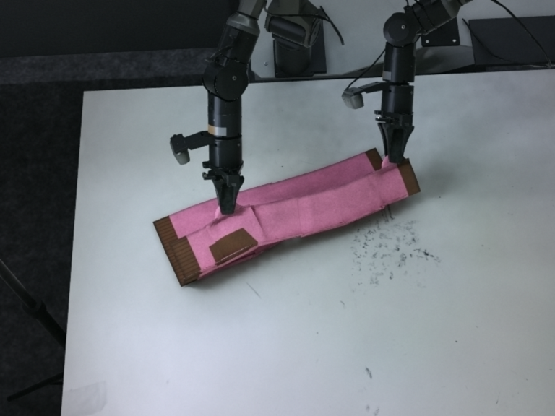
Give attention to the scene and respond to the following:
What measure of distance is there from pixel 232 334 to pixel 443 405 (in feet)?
1.266

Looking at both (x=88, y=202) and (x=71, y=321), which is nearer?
(x=71, y=321)

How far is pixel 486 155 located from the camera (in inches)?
66.01

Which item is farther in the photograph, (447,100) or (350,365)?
(447,100)

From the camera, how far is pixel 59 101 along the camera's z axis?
2.647 metres

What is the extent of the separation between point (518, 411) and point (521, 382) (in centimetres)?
5.1

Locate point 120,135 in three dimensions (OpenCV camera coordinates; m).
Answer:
(-0.313, -0.145, 1.720)

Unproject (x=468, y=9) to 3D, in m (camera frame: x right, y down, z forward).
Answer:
(0.404, -0.420, 1.825)

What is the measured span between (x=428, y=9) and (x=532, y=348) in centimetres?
61.7

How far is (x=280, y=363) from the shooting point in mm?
1513

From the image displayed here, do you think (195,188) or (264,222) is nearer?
(264,222)

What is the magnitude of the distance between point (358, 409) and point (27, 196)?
1403 mm

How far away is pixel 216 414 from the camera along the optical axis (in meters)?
1.478

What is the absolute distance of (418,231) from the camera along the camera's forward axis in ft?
5.290

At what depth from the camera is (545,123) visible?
1703mm

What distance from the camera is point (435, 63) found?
1.928m

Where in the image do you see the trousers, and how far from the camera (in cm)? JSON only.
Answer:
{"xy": [335, 204], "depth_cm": 156.2}

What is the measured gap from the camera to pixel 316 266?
5.211 ft
